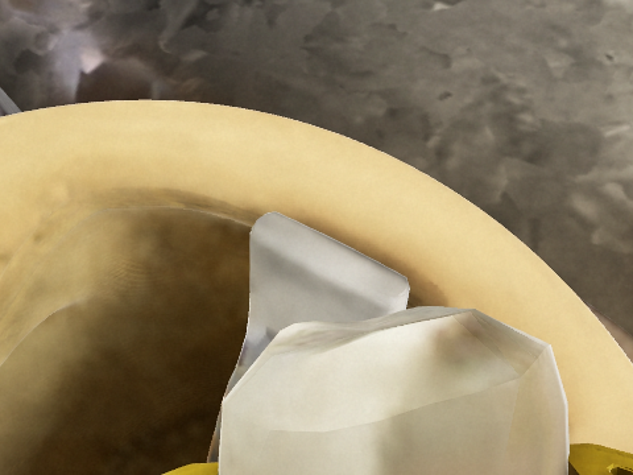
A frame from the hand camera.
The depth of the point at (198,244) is 234 mm.
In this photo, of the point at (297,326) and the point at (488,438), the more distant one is the point at (297,326).
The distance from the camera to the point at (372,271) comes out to 159 mm.
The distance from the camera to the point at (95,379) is 287 mm.
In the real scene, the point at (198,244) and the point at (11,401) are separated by 101 mm, point to point.
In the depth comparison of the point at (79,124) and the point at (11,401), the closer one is the point at (79,124).
